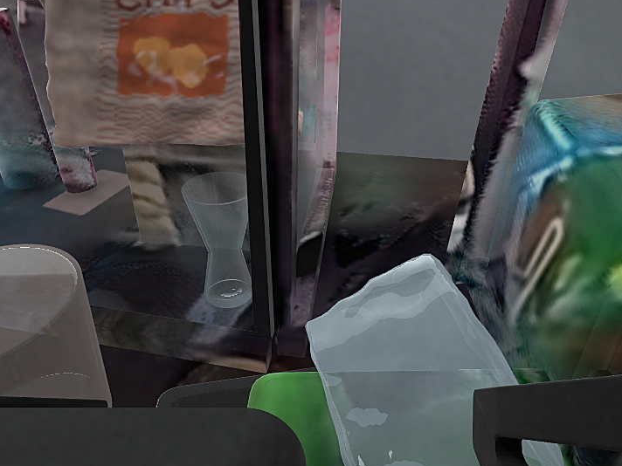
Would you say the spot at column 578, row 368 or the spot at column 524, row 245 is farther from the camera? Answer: Probably the spot at column 524, row 245.
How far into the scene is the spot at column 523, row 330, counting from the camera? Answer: Roughly 265 mm.
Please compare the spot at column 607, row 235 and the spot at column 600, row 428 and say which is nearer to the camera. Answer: The spot at column 600, row 428 sits closer.
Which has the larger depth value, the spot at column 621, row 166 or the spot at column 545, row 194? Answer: Looks like the spot at column 545, row 194.
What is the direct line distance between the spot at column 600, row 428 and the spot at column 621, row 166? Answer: I'd say 159 mm.
